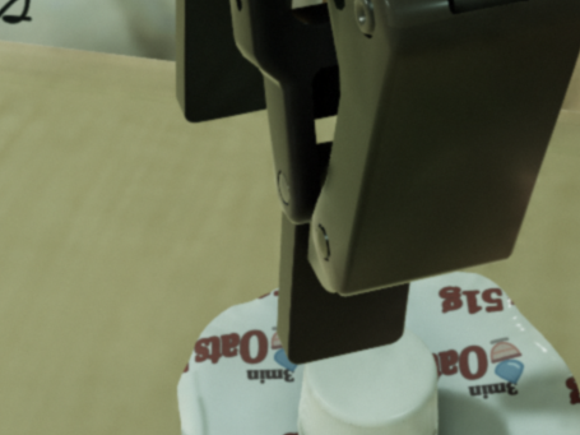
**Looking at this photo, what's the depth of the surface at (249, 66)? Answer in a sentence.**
From the look of it, the surface at (249, 66) is 330 millimetres from the camera.

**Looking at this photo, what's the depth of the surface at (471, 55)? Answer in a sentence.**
From the look of it, the surface at (471, 55) is 203 millimetres from the camera.

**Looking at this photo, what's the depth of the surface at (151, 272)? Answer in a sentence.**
From the look of it, the surface at (151, 272) is 528 millimetres from the camera.

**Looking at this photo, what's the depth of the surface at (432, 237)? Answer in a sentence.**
From the look of it, the surface at (432, 237) is 234 millimetres from the camera.

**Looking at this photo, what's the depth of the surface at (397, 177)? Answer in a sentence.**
From the look of it, the surface at (397, 177) is 219 millimetres from the camera.

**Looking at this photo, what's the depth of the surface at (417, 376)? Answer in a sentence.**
From the look of it, the surface at (417, 376) is 370 millimetres from the camera.

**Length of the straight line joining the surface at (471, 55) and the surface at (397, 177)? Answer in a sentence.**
distance from the surface at (471, 55) to the surface at (397, 177) is roughly 23 millimetres

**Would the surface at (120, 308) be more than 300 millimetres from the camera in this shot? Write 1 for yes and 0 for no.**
1

